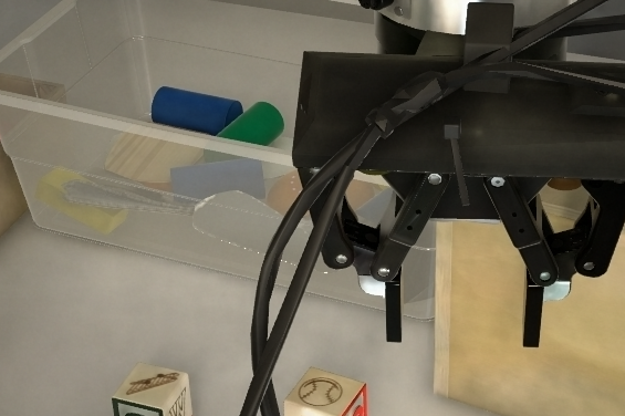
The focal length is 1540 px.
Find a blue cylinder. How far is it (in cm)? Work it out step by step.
Pixel: (184, 102)
Edges: (192, 130), (200, 93)
Size in the image = sqrt((200 - 192)**2 + (130 - 93)**2) = 38 px
Real size ~ 2.7 cm
Depth = focal length * real size / size in the image = 1540 * 2.7 / 38 = 109.4 cm
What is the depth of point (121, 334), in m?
0.930
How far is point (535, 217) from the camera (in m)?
0.648
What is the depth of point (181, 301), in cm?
95.4
